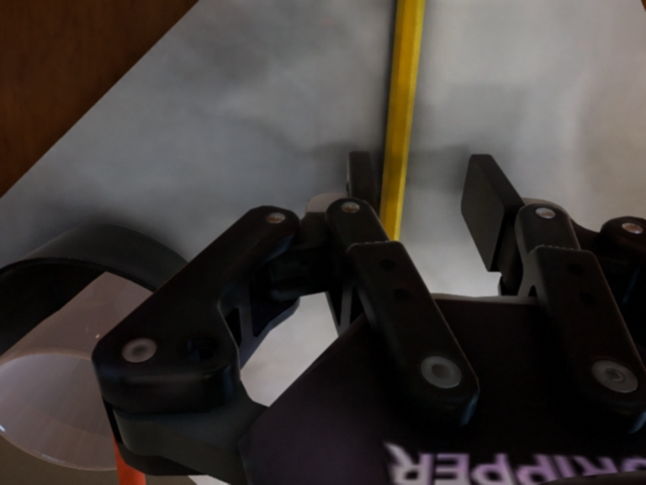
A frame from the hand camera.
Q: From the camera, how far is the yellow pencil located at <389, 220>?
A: Roughly 7.0 inches.
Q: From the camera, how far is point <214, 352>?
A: Roughly 3.3 inches.
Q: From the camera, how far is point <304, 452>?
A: Roughly 2.7 inches.
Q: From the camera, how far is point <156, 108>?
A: Roughly 6.5 inches.
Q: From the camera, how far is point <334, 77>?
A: Roughly 6.2 inches.
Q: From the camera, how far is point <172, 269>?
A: Roughly 7.0 inches.
